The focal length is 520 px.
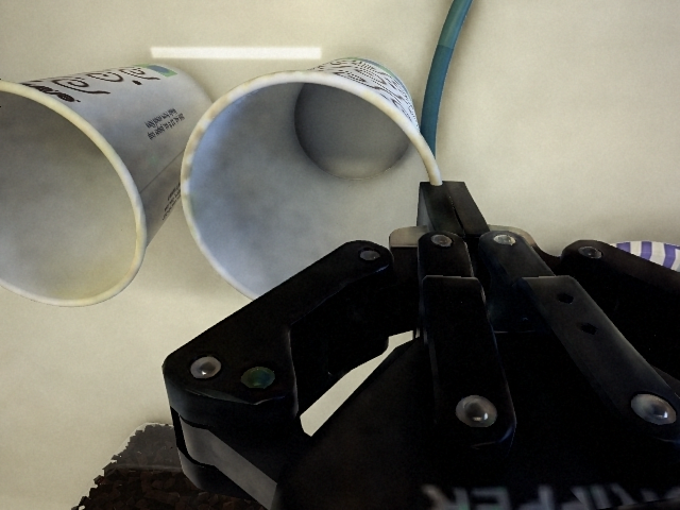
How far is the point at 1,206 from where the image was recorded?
0.22 m

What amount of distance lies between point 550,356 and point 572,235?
209mm

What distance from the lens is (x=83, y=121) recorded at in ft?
0.56

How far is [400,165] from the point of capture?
262 millimetres

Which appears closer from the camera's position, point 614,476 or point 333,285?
point 614,476

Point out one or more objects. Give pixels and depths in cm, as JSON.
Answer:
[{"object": "blue cable", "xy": [426, 121], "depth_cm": 24.3}]

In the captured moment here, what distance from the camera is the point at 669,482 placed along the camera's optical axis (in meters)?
0.07

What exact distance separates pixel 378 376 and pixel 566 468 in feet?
0.10

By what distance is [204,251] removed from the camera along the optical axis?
186 mm

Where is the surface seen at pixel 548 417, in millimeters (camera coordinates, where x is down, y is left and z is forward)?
(25, -33, 82)

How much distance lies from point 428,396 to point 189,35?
23.8 centimetres

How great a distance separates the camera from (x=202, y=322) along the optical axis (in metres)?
0.35

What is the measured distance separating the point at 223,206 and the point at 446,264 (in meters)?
0.11

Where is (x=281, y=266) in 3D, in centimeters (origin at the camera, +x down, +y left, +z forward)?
(0.4, 2.4, 21.0)

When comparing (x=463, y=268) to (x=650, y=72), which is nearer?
(x=463, y=268)

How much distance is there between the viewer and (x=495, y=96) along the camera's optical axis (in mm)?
252

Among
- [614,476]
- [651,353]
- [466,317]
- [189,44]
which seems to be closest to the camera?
[614,476]

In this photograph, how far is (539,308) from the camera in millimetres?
96
